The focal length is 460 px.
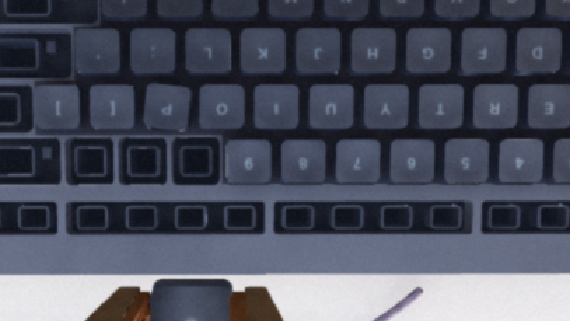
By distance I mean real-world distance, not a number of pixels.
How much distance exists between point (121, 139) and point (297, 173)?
0.065 metres

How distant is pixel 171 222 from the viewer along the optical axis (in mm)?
168

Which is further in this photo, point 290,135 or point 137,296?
point 290,135

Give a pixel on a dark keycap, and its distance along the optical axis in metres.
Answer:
(186, 314), 0.083 metres

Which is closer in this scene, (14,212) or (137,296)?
(137,296)

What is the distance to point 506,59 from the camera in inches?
6.93

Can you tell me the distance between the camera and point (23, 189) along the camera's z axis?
0.155m

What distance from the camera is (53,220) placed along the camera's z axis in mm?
161

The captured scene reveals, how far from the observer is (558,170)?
17.4 centimetres

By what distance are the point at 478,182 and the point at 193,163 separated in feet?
0.342

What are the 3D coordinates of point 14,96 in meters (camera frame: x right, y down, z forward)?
(-0.099, -0.024, 0.158)

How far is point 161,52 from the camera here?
157 millimetres

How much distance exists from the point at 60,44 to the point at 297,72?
87 mm

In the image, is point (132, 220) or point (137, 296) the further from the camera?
point (132, 220)

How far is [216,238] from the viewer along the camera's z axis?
0.164m

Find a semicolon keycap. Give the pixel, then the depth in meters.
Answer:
[144, 51], 0.156 meters

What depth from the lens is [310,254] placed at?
0.168 meters

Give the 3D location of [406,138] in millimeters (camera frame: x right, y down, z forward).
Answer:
(43, -8, 172)
